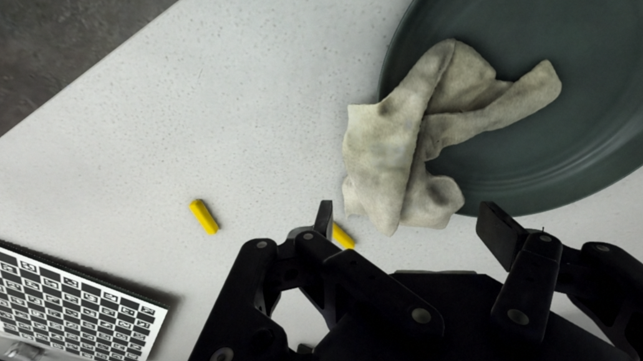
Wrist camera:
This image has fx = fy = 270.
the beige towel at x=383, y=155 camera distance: 20.0 cm
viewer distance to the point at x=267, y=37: 22.3 cm
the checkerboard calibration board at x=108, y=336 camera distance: 58.0 cm
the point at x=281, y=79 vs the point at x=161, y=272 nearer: The point at x=281, y=79
